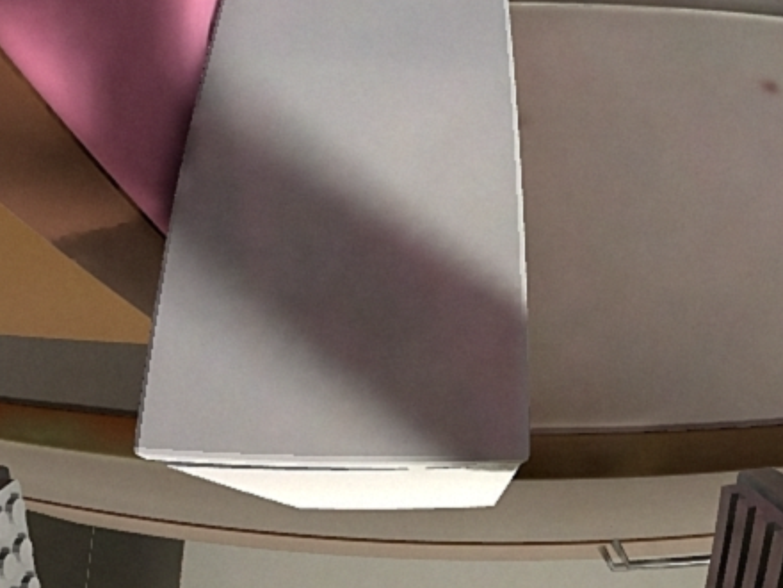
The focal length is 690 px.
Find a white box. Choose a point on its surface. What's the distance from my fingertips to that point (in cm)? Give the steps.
Where the fingertips would meet: at (370, 543), depth ≈ 8.0 cm
White box: at (383, 9), depth ≈ 11.4 cm
Forward = object depth - fingertip depth = 11.4 - 8.0 = 3.4 cm
Right of the fingertips ≈ 0.1 cm
Down from the fingertips ≈ -7.7 cm
Straight-line distance = sqrt(forward^2 + right^2 + down^2) = sqrt(3.4^2 + 0.1^2 + (-7.7)^2) = 8.4 cm
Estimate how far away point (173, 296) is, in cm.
9.1
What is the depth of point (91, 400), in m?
0.339
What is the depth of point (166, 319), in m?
0.089
